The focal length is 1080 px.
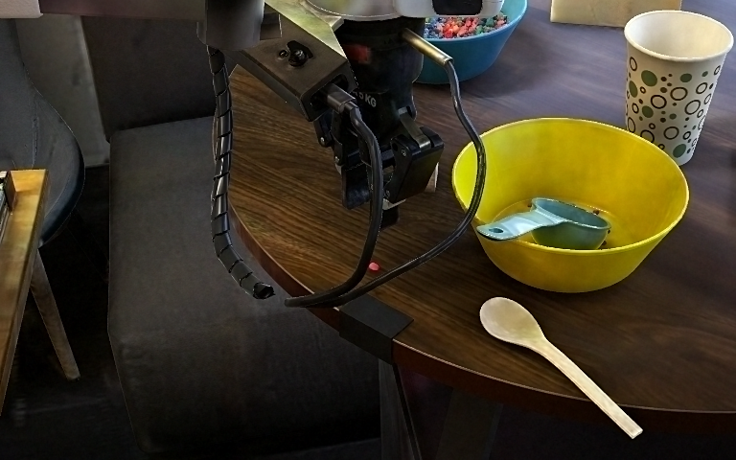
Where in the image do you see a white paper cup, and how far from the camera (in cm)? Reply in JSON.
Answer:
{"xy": [670, 109], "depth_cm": 89.8}

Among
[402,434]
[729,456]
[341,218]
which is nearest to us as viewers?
[341,218]

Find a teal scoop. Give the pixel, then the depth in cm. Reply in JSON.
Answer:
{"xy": [578, 230], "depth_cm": 79.4}

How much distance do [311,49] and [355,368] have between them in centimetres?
135.0

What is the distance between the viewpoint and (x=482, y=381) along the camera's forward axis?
2.451 feet

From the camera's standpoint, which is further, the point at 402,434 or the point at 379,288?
the point at 402,434

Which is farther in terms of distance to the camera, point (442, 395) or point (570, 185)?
point (442, 395)

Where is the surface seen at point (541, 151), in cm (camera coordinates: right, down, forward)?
(14.3, -6.4, 88.3)

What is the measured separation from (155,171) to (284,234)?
4.295ft

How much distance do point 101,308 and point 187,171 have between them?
0.46 metres

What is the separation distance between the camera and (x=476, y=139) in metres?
0.62

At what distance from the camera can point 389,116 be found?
27.88 inches

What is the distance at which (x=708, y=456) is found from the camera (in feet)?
3.96

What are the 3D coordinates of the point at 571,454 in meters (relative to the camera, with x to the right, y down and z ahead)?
(0.230, 0.253, 1.215)

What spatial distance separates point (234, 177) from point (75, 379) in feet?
4.56

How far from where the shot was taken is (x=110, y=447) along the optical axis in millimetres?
2062

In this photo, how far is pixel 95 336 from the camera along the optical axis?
231.1cm

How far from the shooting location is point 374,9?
0.65m

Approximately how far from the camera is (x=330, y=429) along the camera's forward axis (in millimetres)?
2080

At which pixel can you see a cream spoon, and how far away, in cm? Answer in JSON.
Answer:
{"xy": [494, 317], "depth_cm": 78.1}
